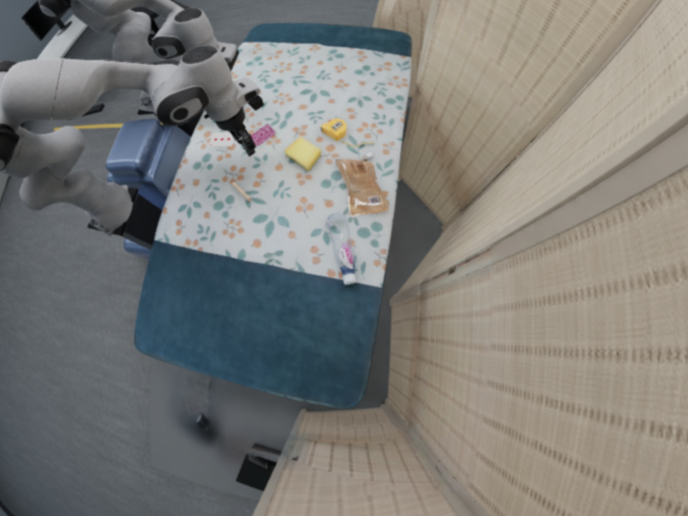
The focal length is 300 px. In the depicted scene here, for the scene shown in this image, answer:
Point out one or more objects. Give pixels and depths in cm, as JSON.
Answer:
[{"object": "brown spout pouch", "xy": [351, 170], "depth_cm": 82.6}, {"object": "yellow sponge", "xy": [301, 154], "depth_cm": 82.7}, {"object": "yellow tape measure", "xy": [336, 125], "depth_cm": 84.3}, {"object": "clear plastic bottle", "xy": [335, 227], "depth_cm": 75.7}]

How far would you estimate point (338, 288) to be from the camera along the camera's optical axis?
2.522ft

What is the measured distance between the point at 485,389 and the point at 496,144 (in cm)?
77.8

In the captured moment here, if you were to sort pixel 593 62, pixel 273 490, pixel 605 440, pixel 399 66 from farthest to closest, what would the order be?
pixel 399 66, pixel 273 490, pixel 593 62, pixel 605 440

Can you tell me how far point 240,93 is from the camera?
0.57m

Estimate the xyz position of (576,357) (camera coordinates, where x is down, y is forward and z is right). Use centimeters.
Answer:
(10.8, 24.5, 25.3)

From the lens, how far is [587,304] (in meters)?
0.24

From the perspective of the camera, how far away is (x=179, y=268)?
0.79 meters

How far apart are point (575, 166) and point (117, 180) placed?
53.72 inches

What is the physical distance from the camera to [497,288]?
17.64 inches

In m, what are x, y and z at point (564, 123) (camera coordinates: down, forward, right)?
(-0.292, 0.479, 0.476)

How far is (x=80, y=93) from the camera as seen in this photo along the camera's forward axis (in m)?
0.30

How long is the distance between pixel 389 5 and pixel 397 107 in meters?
0.66

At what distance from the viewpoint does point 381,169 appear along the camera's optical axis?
84.4 cm

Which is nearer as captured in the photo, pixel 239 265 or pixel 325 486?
pixel 325 486

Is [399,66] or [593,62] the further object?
[399,66]

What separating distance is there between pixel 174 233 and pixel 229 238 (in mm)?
194

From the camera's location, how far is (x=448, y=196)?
4.342ft
